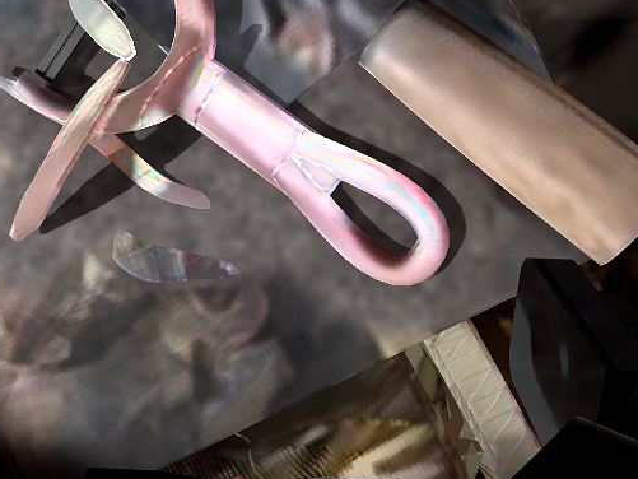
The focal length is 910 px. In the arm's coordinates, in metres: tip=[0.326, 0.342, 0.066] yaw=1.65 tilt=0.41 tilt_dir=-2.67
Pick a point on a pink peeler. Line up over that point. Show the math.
Pink peeler: pixel (246, 125)
Where the gripper would land: (319, 262)
Offset right in the image ~ -0.023 m
Offset up in the image ~ 0.040 m
Image right, in the arm's axes = (cos(yaw), sin(yaw)) = (cos(1.65), sin(1.65)) = (-0.079, 0.997)
Image up, in the arm's axes = (-sin(yaw), cos(yaw)) = (-0.997, -0.079)
Move = offset right * image right + offset up * image up = -0.023 * (-0.079, 0.997) + 0.040 * (-0.997, -0.079) = (-0.038, -0.026) m
New position = tip + move = (0.326, 0.342) + (-0.038, -0.026) = (0.288, 0.316) m
Length of the move = sqrt((-0.038)**2 + (-0.026)**2) = 0.046 m
Already lined up (within 0.02 m)? 0.046 >= 0.02, so no
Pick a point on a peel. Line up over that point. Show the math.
Peel: pixel (155, 266)
Where the gripper would land: (319, 262)
Offset right in the image ~ -0.049 m
Offset up in the image ~ -0.004 m
Image right, in the arm's axes = (cos(yaw), sin(yaw)) = (cos(1.65), sin(1.65)) = (-0.079, 0.997)
Image up, in the arm's axes = (-sin(yaw), cos(yaw)) = (-0.997, -0.079)
Move = offset right * image right + offset up * image up = -0.049 * (-0.079, 0.997) + (-0.004) * (-0.997, -0.079) = (0.008, -0.049) m
New position = tip + move = (0.326, 0.342) + (0.008, -0.049) = (0.334, 0.293) m
Length of the move = sqrt(0.008**2 + (-0.049)**2) = 0.050 m
Already lined up (within 0.02 m)? 0.050 >= 0.02, so no
